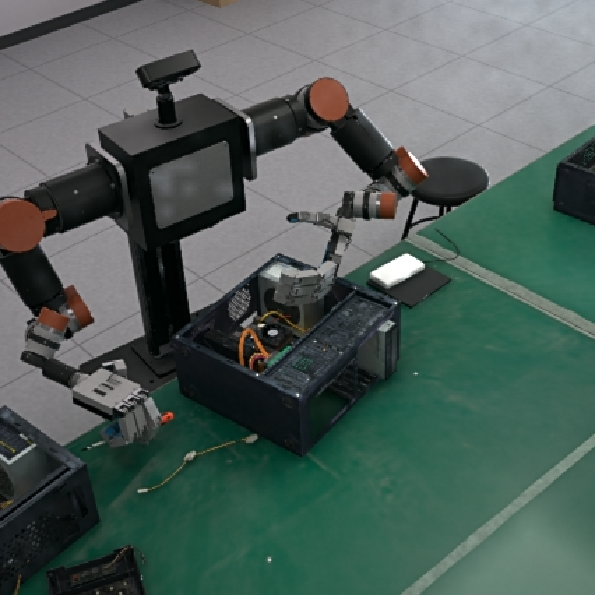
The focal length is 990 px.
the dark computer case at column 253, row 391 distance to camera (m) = 2.2
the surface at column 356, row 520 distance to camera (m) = 2.1
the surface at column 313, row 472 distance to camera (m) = 2.2
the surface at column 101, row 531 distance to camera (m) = 2.1
